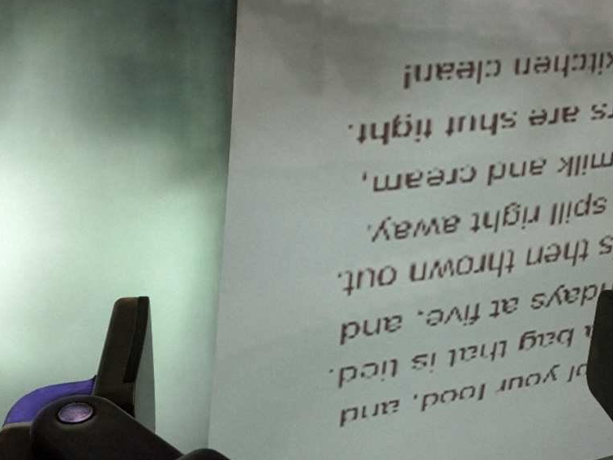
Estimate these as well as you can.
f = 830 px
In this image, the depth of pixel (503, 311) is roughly 0.25m.
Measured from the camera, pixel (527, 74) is 0.22m away.
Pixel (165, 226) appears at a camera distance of 0.21m.
